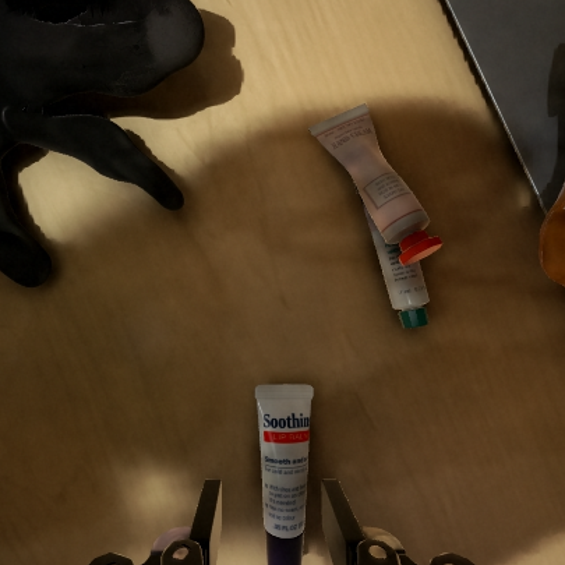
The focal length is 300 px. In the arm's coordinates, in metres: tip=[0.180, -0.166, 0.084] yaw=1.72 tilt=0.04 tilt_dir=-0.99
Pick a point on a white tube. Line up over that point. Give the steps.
White tube: pixel (281, 403)
Where the gripper would land: (270, 484)
Gap right in the picture: about 0.004 m
Gap up in the picture: about 0.040 m
Picture right, in the arm's axes = (cos(yaw), sin(yaw)) = (cos(1.72), sin(1.72)) = (-0.149, 0.989)
Picture up, in the arm's axes = (-sin(yaw), cos(yaw)) = (-0.989, -0.149)
Move = gap right * picture right + gap up * picture up = 0.004 * (-0.149, 0.989) + 0.040 * (-0.989, -0.149) = (-0.040, -0.002) m
Goal = tip + move = (0.180, -0.166) + (-0.040, -0.002) = (0.140, -0.168) m
Distance to move = sqrt((-0.040)^2 + (-0.002)^2) = 0.040 m
Already lined up (within 0.02 m)? 0.040 >= 0.02, so no
